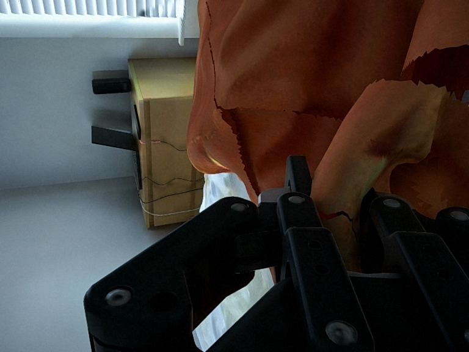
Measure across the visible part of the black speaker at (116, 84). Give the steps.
Physical size ≈ 18.8 cm
Endpoints: (92, 86), (130, 84)
Size in the image = sqrt((130 - 92)^2 + (86 - 84)^2) = 38 px
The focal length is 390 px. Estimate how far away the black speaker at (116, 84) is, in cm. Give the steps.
Depth = focal length * physical size / size in the image = 390 * 18.8 / 38 = 192.9 cm
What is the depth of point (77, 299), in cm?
182.2
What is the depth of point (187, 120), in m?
1.852
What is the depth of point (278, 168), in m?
0.285
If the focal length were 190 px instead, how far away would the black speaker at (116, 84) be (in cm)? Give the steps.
Depth = focal length * physical size / size in the image = 190 * 18.8 / 38 = 94.0 cm
